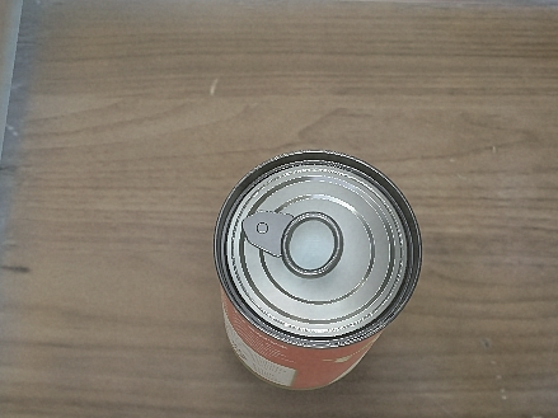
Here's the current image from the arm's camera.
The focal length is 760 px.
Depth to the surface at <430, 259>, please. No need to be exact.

About 35 cm

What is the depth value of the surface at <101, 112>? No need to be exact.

About 37 cm

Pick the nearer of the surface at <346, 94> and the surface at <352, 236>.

The surface at <352, 236>

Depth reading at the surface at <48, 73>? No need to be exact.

About 38 cm

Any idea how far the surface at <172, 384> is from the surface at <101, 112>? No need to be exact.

About 14 cm

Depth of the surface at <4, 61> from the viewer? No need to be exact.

About 38 cm

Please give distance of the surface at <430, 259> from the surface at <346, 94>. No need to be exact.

About 9 cm

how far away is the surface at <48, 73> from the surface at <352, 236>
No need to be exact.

About 21 cm

